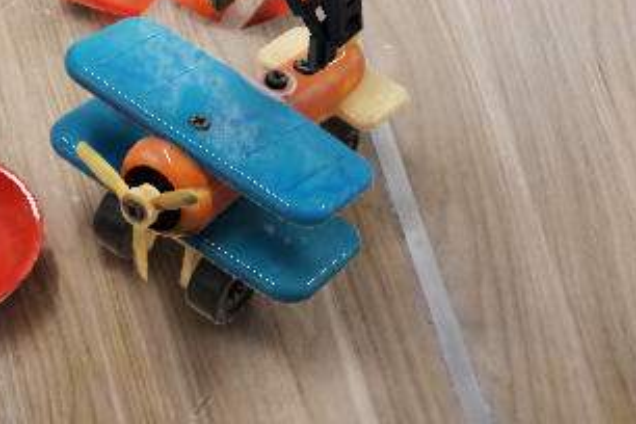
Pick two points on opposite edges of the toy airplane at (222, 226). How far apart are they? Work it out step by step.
Real span ≈ 19.0 cm
Edge pixels: (216, 324), (232, 69)
Span in pixels = √((232 - 216)² + (324 - 69)²) = 256 px
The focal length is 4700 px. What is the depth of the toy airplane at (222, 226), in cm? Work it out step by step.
Distance from the camera = focal length × real span / span in pixels = 4700 × 19.0 / 256 = 348.8 cm
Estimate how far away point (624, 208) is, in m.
3.590
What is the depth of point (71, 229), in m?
3.567
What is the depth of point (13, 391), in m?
3.461
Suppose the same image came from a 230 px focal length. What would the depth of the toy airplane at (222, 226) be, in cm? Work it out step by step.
Distance from the camera = focal length × real span / span in pixels = 230 × 19.0 / 256 = 17.1 cm
